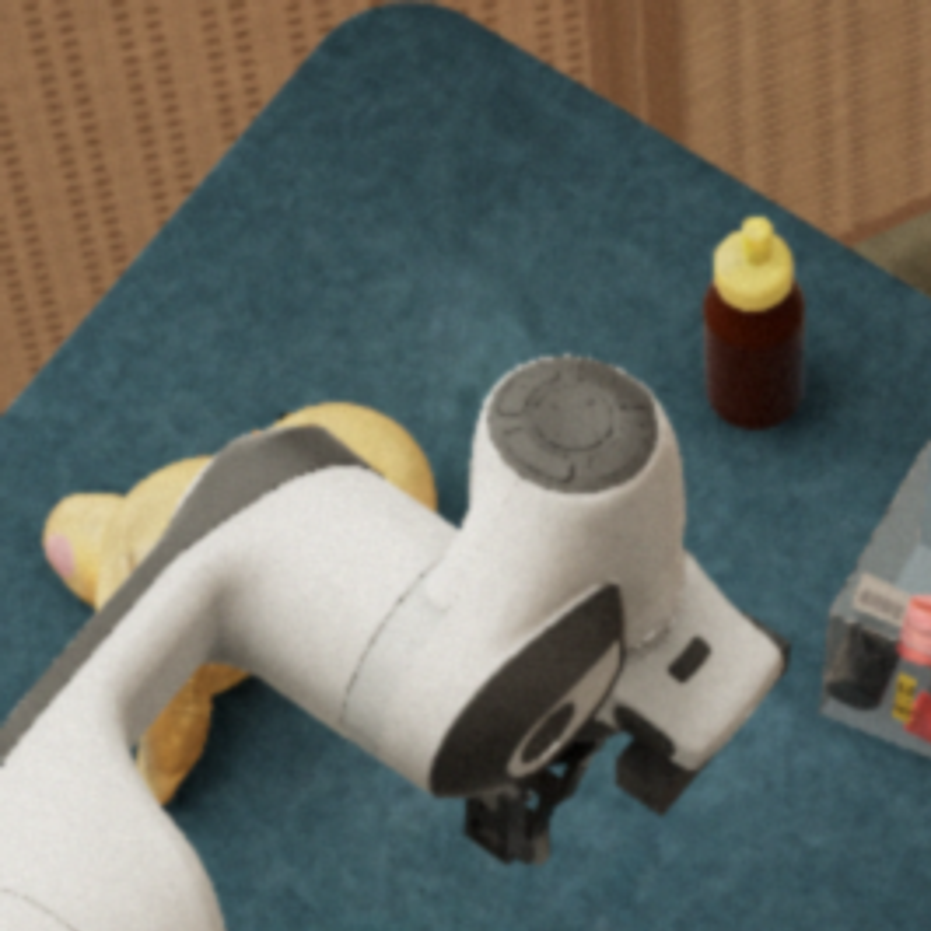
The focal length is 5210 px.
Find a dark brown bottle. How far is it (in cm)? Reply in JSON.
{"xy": [747, 390], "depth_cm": 277.4}
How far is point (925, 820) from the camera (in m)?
2.716
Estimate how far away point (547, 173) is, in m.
2.889
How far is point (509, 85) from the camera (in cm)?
291.4
